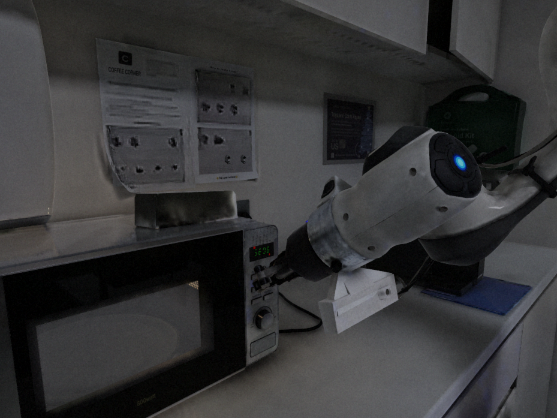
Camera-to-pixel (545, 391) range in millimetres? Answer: About 1407mm.
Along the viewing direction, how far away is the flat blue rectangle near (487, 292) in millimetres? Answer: About 983mm.
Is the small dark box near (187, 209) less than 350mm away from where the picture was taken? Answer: No.
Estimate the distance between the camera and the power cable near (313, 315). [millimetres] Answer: About 848mm.
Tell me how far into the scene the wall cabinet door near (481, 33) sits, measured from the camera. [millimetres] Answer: About 1223mm.
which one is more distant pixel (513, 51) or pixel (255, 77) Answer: Pixel (513, 51).
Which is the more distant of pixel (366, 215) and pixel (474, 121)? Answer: Pixel (474, 121).
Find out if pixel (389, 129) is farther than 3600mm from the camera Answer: No.
